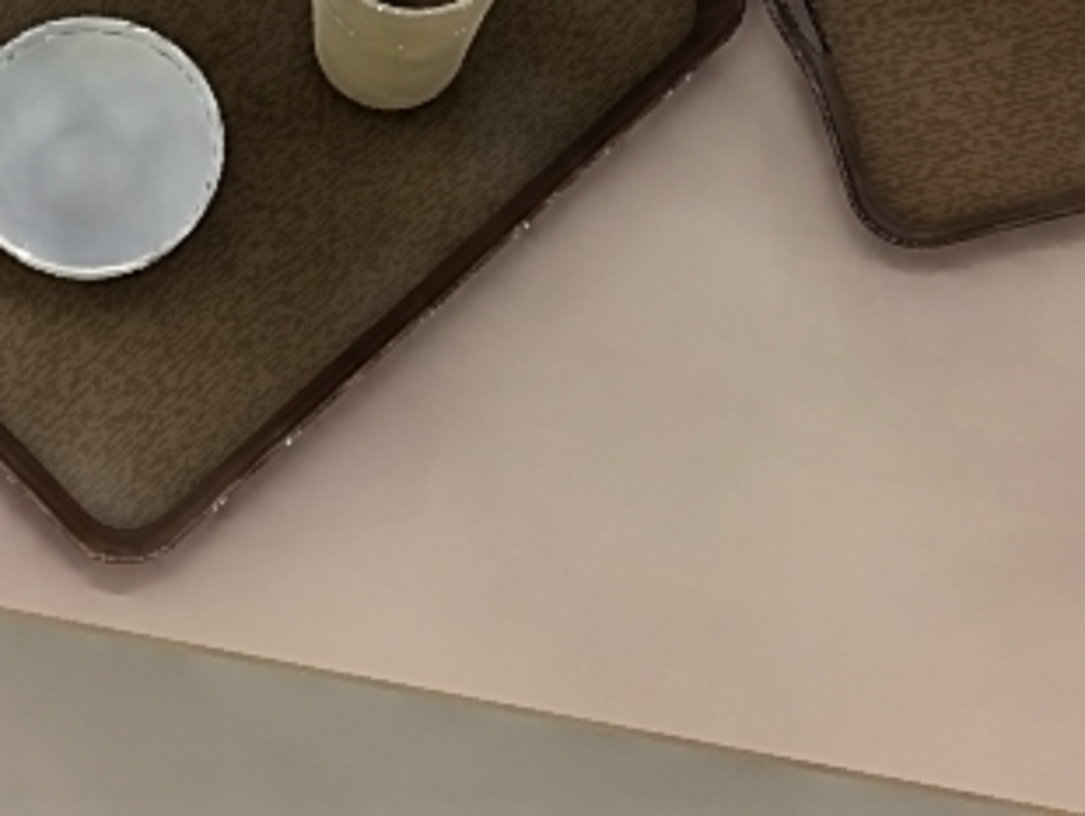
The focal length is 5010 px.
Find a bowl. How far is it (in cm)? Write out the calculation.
Position in the image: (117, 152)
Opposite edges: (89, 17), (89, 280)
Span in the image = 280 - 17 = 263 px
Real span ~ 11.7 cm
Distance from the camera = focal length * real span / span in the image = 5010 * 11.7 / 263 = 222.9 cm
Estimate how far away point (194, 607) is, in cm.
210.9
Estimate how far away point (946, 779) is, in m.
2.102
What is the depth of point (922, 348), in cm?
217.0
